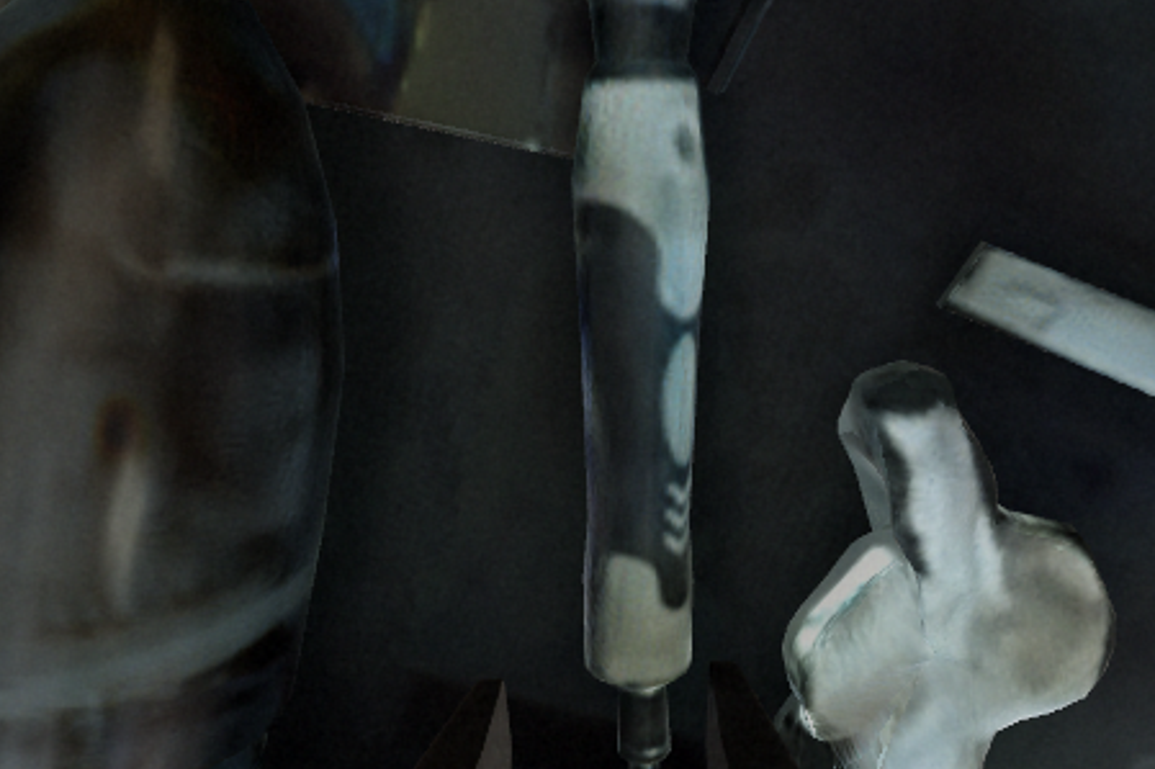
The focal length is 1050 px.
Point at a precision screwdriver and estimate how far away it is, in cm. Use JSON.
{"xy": [623, 201], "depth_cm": 12.7}
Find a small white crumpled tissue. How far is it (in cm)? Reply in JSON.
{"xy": [904, 662], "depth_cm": 13.6}
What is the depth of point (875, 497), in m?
0.152
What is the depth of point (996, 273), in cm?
13.8
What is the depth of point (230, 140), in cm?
10.9
